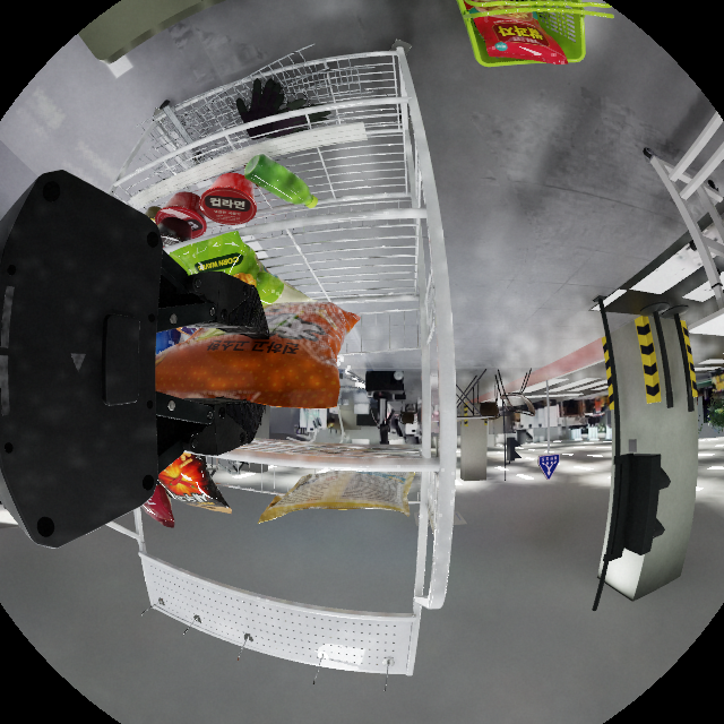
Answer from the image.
distance to the red container seen at column 234, row 195 minus distance to pixel column 285, row 384 (cm):
33
farthest of the snack rack seen at column 330, row 460 and the green basket seen at column 483, row 54:
green basket
extra depth of pixel column 289, row 52 over pixel column 405, row 465 (cm):
20
pixel column 570, row 216 camera depth (cm):
99
nearest to cam (pixel column 204, row 66|pixel column 388, row 282):
pixel column 204, row 66
